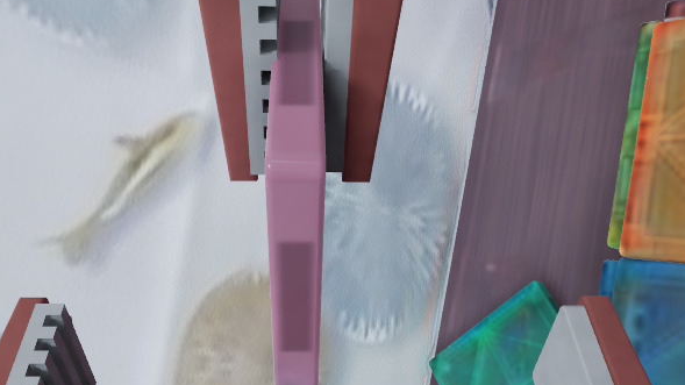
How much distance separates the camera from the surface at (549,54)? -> Maybe 34 centimeters.
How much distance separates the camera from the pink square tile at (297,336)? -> Maybe 8 centimeters.
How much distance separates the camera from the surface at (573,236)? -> Maybe 31 centimeters.
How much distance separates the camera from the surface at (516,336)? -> Maybe 31 centimeters.
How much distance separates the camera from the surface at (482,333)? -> Maybe 33 centimeters.
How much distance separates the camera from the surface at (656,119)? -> Maybe 21 centimeters.
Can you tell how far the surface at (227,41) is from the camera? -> The depth is 8 centimeters.
